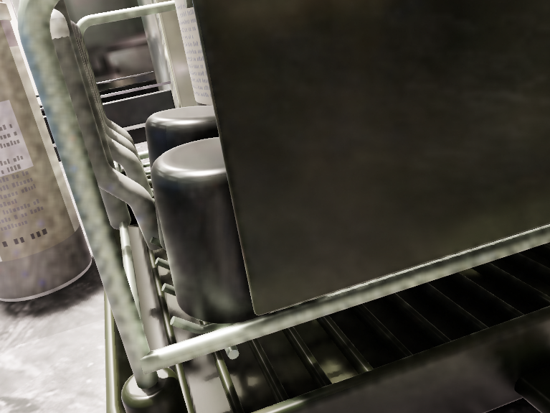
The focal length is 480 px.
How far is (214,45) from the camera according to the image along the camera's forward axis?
116mm

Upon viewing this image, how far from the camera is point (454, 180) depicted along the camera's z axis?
15.2 cm

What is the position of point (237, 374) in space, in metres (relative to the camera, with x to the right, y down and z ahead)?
(-0.016, 0.074, 0.206)

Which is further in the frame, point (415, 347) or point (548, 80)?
point (415, 347)

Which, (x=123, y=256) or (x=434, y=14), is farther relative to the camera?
(x=123, y=256)

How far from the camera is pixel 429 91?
139 mm

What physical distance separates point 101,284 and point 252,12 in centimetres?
25.9

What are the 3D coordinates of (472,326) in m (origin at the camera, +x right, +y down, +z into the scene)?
(0.084, 0.052, 0.208)

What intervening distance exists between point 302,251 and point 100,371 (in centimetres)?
15.5

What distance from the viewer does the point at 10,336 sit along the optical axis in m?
0.28

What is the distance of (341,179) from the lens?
138 millimetres

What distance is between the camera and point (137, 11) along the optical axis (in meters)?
0.35

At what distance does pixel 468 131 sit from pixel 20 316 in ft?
0.94

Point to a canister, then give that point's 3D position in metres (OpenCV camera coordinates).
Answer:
[8,136], at (-0.164, -0.043, 0.288)

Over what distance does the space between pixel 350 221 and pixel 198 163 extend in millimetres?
48

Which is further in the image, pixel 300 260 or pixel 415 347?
pixel 415 347

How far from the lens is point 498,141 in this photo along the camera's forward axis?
0.501ft

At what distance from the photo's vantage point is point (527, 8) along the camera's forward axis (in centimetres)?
14.1
